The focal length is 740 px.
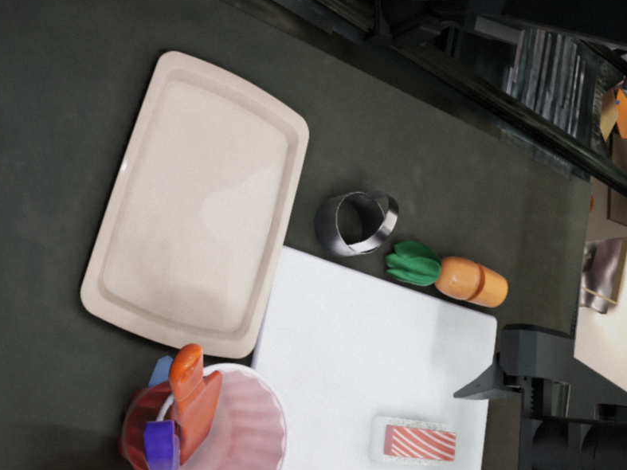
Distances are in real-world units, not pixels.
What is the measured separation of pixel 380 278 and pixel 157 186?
233mm

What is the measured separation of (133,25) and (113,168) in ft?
0.39

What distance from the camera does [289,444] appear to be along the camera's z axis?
19.39 inches

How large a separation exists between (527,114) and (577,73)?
0.15m

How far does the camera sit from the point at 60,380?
1.712 feet

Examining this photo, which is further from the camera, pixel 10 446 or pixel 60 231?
pixel 60 231

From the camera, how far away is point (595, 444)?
483 millimetres

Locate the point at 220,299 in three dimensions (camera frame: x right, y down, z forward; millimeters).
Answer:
(-74, 52, 594)

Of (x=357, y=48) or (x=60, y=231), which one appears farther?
(x=357, y=48)

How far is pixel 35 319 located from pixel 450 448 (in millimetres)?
372

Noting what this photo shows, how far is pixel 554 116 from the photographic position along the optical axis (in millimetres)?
878

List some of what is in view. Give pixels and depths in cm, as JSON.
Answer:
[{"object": "blue utensil", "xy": [161, 439], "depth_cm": 39.2}, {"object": "red utensil", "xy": [182, 375], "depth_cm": 38.6}, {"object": "orange carrot", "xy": [464, 271], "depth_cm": 70.5}, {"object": "steel biscuit cutter", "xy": [373, 218], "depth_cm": 67.4}, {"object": "tray", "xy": [199, 169], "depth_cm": 59.7}, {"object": "red striped block", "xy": [419, 440], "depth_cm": 64.5}]

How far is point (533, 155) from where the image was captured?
844 millimetres

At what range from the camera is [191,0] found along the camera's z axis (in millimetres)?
615

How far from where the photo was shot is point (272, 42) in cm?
65.6

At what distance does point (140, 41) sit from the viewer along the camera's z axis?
1.918ft

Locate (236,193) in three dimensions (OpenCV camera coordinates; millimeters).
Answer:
(-64, -35, 614)

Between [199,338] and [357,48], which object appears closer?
[199,338]
